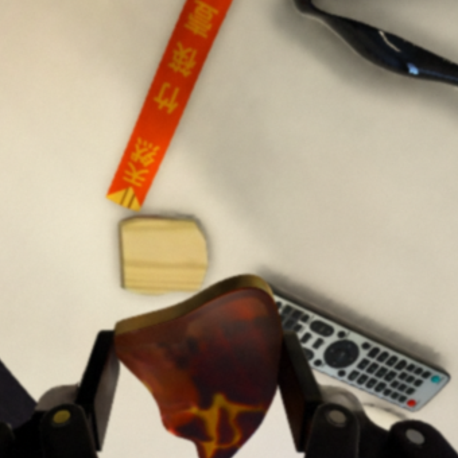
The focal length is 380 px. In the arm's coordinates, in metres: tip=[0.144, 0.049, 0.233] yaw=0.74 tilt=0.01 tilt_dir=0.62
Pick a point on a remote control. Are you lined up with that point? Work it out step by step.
Remote control: pixel (344, 360)
Going straight down, the gripper lands at: (191, 217)
Offset right in the picture ≈ 0.128 m
Offset up in the picture ≈ -0.119 m
Picture right, in the arm's axes = (cos(yaw), sin(yaw)) = (cos(0.74), sin(0.74)) = (0.738, 0.674)
Picture up, in the arm's axes = (-sin(yaw), cos(yaw)) = (-0.674, 0.738)
Move = offset right · picture right + offset up · picture up = 0.128 · (0.738, 0.674) + (-0.119) · (-0.674, 0.738) = (0.175, -0.002) m
New position = tip + move = (0.144, 0.049) + (0.175, -0.002) = (0.319, 0.047) m
Distance to move = √(0.175² + (-0.002)²) = 0.175 m
Lined up (within 0.02 m)? 0.175 ≥ 0.02, so no
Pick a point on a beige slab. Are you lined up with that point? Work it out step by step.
Beige slab: pixel (143, 262)
Going straight down, the gripper lands at: (191, 217)
Offset right in the picture ≈ -0.037 m
Offset up in the picture ≈ -0.034 m
Picture right, in the arm's axes = (cos(yaw), sin(yaw)) = (cos(0.74), sin(0.74)) = (0.738, 0.674)
Picture up, in the arm's axes = (-sin(yaw), cos(yaw)) = (-0.674, 0.738)
Move = offset right · picture right + offset up · picture up = -0.037 · (0.738, 0.674) + (-0.034) · (-0.674, 0.738) = (-0.004, -0.050) m
New position = tip + move = (0.144, 0.049) + (-0.004, -0.050) = (0.140, -0.001) m
Distance to move = √((-0.004)² + (-0.050)²) = 0.050 m
Lined up (within 0.02 m)? 0.050 ≥ 0.02, so no
